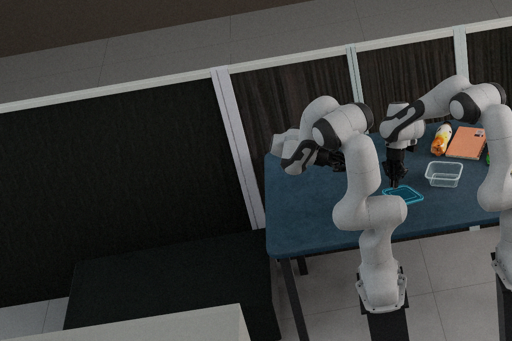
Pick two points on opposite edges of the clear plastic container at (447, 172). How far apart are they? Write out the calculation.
Physical size: about 14.4 cm
Edges: (425, 172), (460, 175)
Apparent size = sqrt((460 - 425)^2 + (175 - 172)^2) = 35 px
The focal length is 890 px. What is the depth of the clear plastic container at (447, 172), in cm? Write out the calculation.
Distance from the camera = focal length * physical size / apparent size = 890 * 14.4 / 35 = 366.2 cm
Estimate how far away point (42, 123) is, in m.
3.94
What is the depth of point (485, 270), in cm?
425.4
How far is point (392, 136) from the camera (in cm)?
331.6
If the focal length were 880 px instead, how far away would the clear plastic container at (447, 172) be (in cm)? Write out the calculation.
Distance from the camera = focal length * physical size / apparent size = 880 * 14.4 / 35 = 362.1 cm
